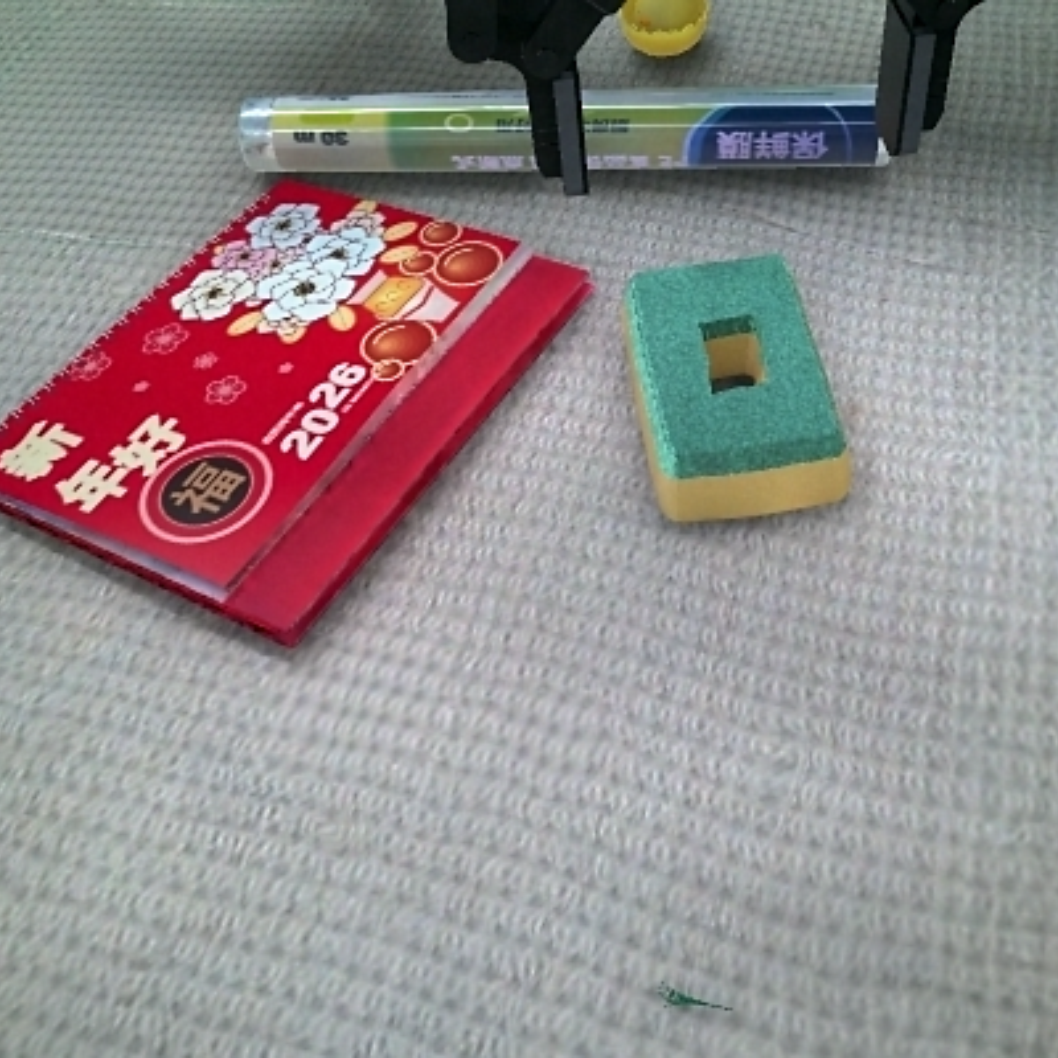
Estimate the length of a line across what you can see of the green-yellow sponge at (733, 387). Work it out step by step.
Physical size ≈ 6.9 cm
Endpoints: (638, 404), (824, 371)
Apparent size = √((824 − 638)² + (404 − 371)²) = 189 px
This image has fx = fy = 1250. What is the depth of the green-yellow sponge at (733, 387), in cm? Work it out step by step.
Distance from the camera = focal length × physical size / apparent size = 1250 × 6.9 / 189 = 45.6 cm
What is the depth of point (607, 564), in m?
0.45
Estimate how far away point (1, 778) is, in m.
0.41
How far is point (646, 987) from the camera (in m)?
0.35
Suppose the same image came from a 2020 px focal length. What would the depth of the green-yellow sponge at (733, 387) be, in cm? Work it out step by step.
Distance from the camera = focal length × physical size / apparent size = 2020 × 6.9 / 189 = 73.7 cm
